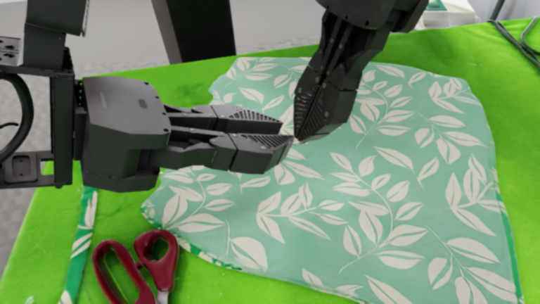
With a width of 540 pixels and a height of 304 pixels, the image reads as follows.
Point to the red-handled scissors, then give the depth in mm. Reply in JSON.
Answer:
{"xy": [162, 270], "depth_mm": 321}

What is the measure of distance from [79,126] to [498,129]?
0.492 metres

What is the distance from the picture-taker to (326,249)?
13.30 inches

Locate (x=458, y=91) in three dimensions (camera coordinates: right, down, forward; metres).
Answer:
(0.283, -0.090, 0.501)

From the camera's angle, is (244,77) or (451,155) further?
(244,77)

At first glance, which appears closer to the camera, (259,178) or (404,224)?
(404,224)

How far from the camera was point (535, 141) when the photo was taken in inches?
17.05

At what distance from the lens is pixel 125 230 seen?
14.39 inches

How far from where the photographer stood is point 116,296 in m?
0.304

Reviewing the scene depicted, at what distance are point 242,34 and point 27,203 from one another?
1518mm

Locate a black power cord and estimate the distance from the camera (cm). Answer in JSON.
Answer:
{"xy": [520, 48], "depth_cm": 57.3}

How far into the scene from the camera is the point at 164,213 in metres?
0.374

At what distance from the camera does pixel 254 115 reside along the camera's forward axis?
0.345 meters

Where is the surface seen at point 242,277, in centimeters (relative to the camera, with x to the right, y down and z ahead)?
(-2.7, 12.2, 32.5)

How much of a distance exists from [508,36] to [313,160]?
46.8 cm

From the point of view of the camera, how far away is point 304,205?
1.227 feet

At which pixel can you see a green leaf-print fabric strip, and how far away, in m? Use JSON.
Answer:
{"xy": [72, 278], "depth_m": 0.329}

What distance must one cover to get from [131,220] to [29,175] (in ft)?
0.458

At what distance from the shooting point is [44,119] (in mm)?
1668
